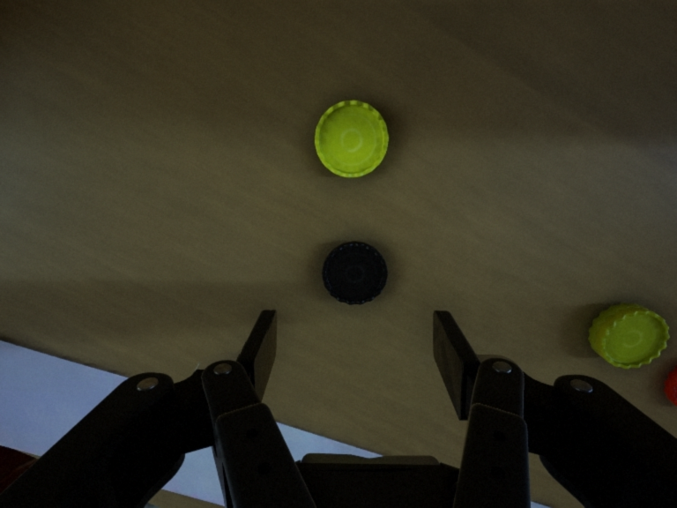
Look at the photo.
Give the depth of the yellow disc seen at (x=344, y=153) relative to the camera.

Roughly 0.152 meters from the viewpoint.

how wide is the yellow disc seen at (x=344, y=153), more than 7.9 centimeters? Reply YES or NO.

NO

